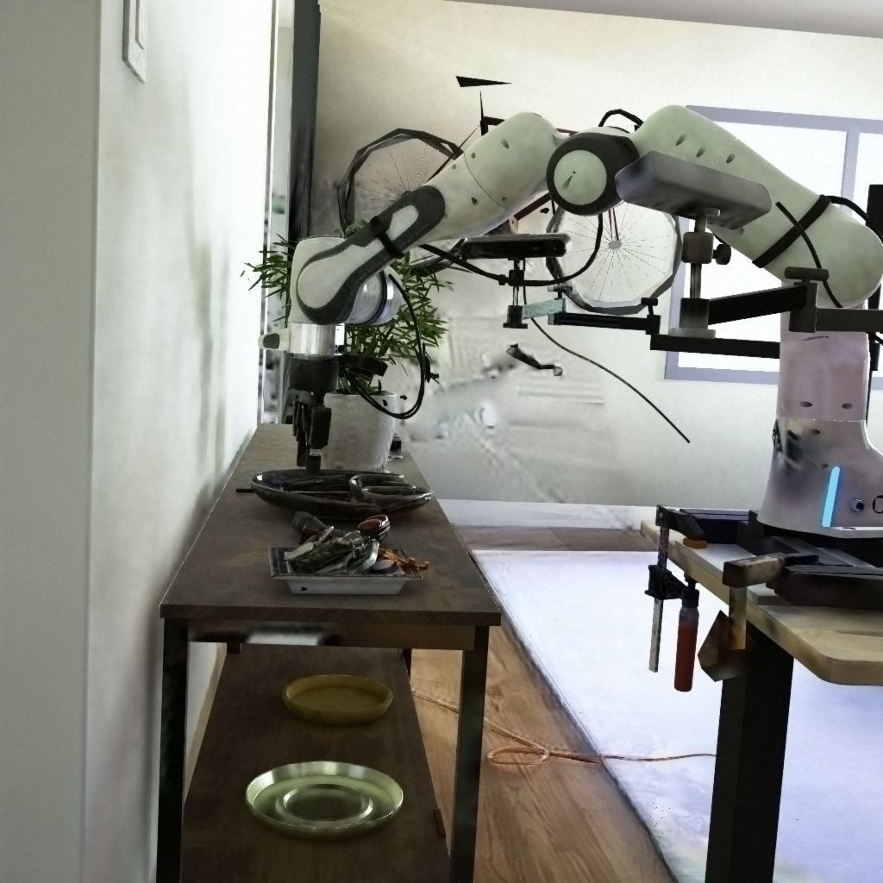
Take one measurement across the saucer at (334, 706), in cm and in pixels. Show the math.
Real size ≈ 17.5 cm
Edges: (282, 699), (392, 699)
Size in pixels = 392 - 282 = 110 px
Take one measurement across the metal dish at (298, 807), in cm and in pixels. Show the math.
Real size ≈ 20.3 cm
Edges: (245, 800), (402, 800)
Size in pixels = 402 - 245 = 157 px
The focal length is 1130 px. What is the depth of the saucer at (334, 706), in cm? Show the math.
Distance from the camera = focal length · real size / size in pixels = 1130 · 17.5 / 110 = 179.8 cm
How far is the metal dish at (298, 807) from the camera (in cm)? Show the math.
Distance from the camera = focal length · real size / size in pixels = 1130 · 20.3 / 157 = 146.1 cm
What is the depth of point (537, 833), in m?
2.361
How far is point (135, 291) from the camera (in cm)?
99.0
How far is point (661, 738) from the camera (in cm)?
291.3
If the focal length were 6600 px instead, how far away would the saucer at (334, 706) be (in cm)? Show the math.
Distance from the camera = focal length · real size / size in pixels = 6600 · 17.5 / 110 = 1050.0 cm
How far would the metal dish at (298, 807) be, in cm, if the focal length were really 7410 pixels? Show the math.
Distance from the camera = focal length · real size / size in pixels = 7410 · 20.3 / 157 = 958.1 cm
